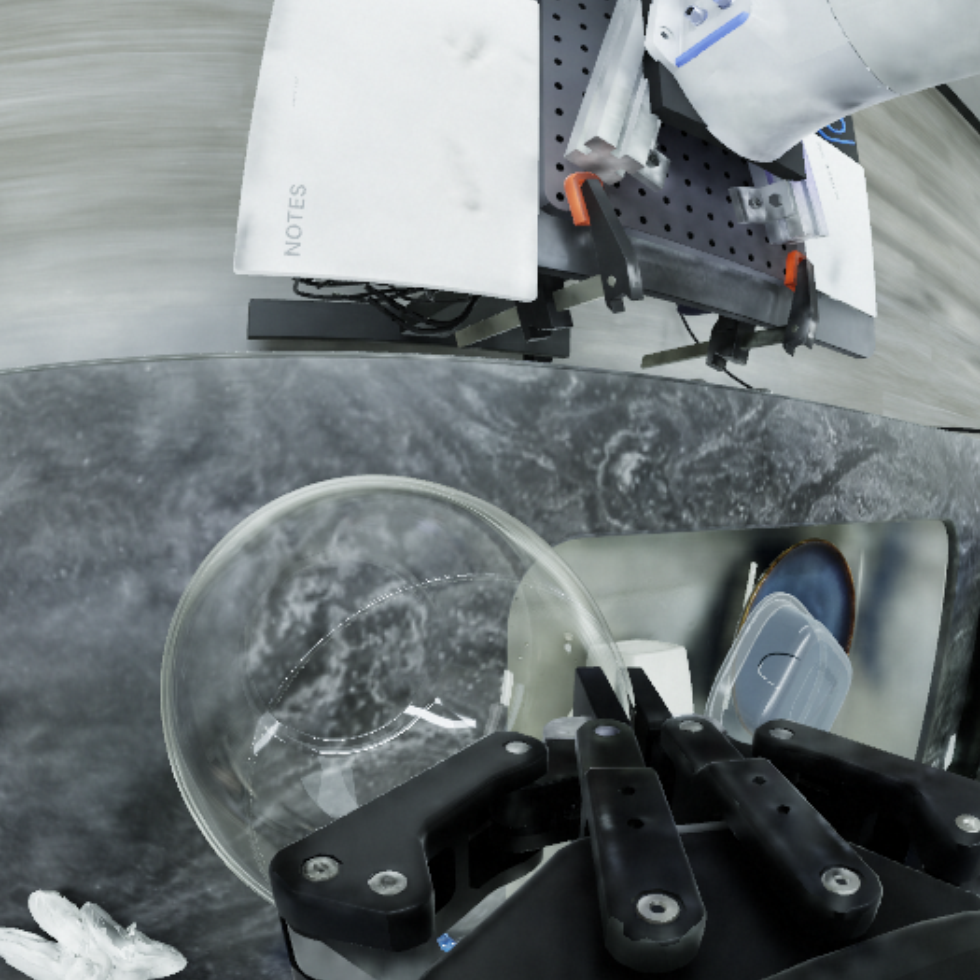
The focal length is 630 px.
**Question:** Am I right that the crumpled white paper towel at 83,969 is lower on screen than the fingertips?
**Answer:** Yes.

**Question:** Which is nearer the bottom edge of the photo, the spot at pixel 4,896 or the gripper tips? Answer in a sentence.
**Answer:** The spot at pixel 4,896 is nearer the bottom of the photo than the gripper tips.

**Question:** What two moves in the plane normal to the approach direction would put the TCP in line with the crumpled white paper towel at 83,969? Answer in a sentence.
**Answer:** You'd go 21.4cm left and 14.6cm down.

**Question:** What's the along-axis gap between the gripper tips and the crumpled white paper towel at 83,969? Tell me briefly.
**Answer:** About 0.7cm along the axis.

